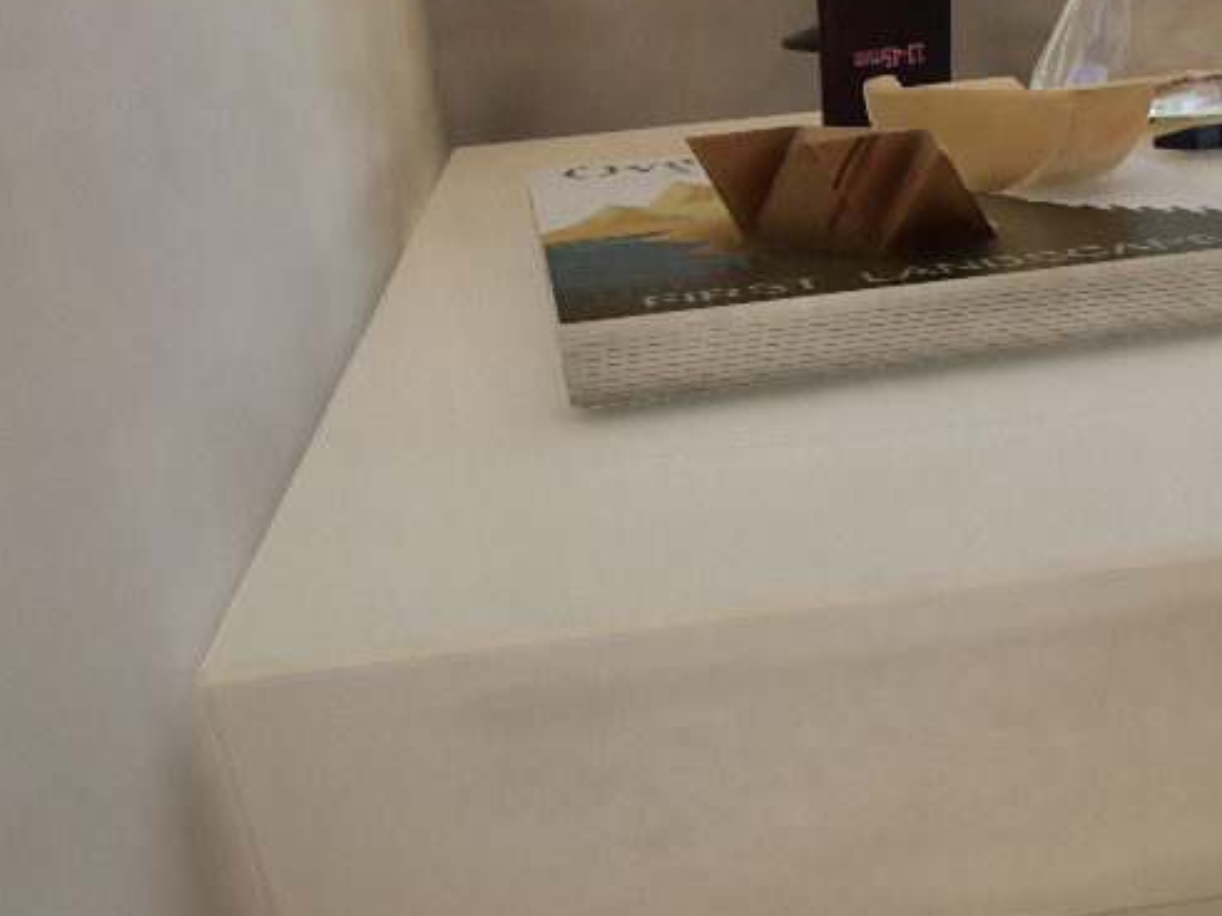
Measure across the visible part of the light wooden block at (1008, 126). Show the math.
Actual span ≈ 2.7 cm
Opposite edges: (1008, 191), (1009, 77)
Apparent span = √((1009 - 1008)² + (191 - 77)²) = 114 px
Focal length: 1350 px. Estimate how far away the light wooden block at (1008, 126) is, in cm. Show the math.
Distance from the camera = focal length · actual span / apparent span = 1350 · 2.7 / 114 = 32.0 cm
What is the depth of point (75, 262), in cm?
15.8
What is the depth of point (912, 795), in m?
0.195
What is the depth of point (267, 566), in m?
0.203
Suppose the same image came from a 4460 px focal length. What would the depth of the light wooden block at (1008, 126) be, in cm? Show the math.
Distance from the camera = focal length · actual span / apparent span = 4460 · 2.7 / 114 = 105.6 cm
